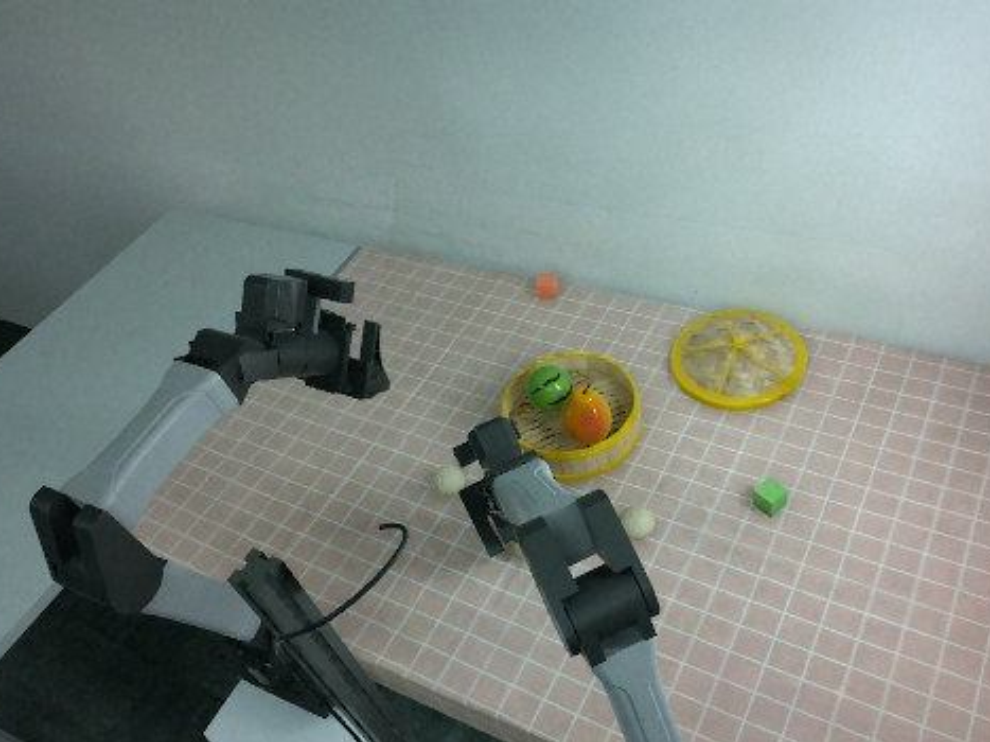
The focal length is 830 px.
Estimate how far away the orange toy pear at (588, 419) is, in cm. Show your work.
Physical size ≈ 8.0 cm
Edges: (568, 399), (605, 436)
Size in pixels = √((605 - 568)² + (436 - 399)²) = 52 px
Depth = focal length × physical size / size in pixels = 830 × 8.0 / 52 = 127.7 cm
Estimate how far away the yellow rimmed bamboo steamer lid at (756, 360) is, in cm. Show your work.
Physical size ≈ 21.7 cm
Edges: (672, 360), (807, 360)
Size in pixels = 807 - 672 = 135 px
Depth = focal length × physical size / size in pixels = 830 × 21.7 / 135 = 133.4 cm
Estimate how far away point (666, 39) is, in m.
1.156
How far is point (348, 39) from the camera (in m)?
1.405
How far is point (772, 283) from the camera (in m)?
1.390
